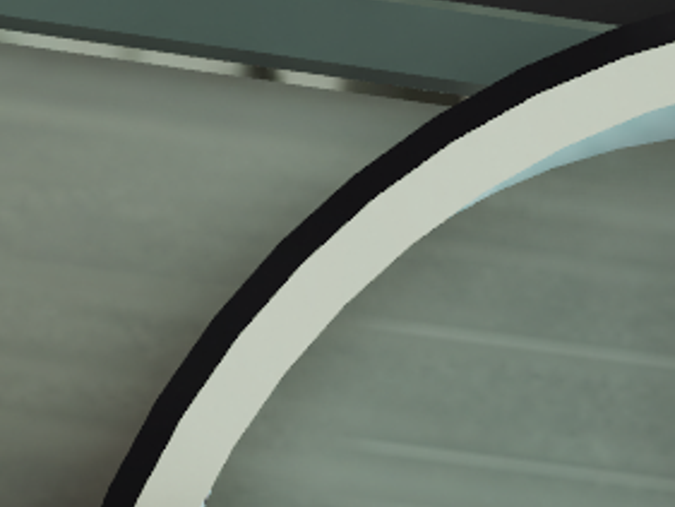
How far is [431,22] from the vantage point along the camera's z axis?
0.115 metres

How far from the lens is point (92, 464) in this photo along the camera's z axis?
0.373ft

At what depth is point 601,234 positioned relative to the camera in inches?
4.63

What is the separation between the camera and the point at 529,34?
11.6 cm

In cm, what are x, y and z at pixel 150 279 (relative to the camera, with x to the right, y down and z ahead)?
(-1.3, 0.2, 11.5)

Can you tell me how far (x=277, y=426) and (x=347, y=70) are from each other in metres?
0.024

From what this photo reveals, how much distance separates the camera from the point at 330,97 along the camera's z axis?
11.6 centimetres

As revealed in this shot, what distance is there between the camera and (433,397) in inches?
4.57

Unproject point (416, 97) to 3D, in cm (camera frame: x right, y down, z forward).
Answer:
(0.5, -1.0, 11.7)

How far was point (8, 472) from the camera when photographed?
0.113 metres

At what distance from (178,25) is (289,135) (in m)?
0.010

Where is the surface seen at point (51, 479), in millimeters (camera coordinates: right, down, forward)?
(-19, 15, 113)

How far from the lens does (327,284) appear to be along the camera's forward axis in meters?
0.082

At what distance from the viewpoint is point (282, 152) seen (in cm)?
11.6
